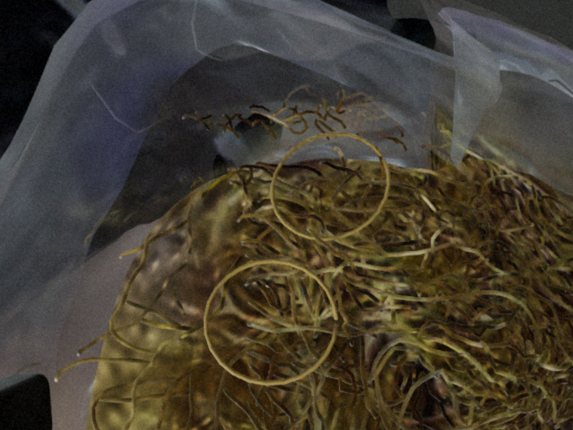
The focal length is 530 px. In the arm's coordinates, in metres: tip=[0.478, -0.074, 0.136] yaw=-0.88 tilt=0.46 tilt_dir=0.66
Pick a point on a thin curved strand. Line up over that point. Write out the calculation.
Thin curved strand: at (227, 276)
Spot straight below the gripper: (339, 401)
Error right in the image ≈ -0.028 m
Error up in the image ≈ 0.028 m
Image right, in the arm's axes = (cos(yaw), sin(yaw)) = (cos(-0.88), sin(-0.88)) = (0.637, -0.771)
Image up, in the arm's axes = (-sin(yaw), cos(yaw)) = (0.771, 0.637)
Move = error right × image right + error up × image up = -0.028 × (0.637, -0.771) + 0.028 × (0.771, 0.637) = (0.004, 0.039) m
Target = tip + move = (0.478, -0.074) + (0.004, 0.039) = (0.482, -0.035) m
Distance to move = √(0.004² + 0.039²) = 0.039 m
Already lined up (within 0.02 m)? 0.039 ≥ 0.02, so no
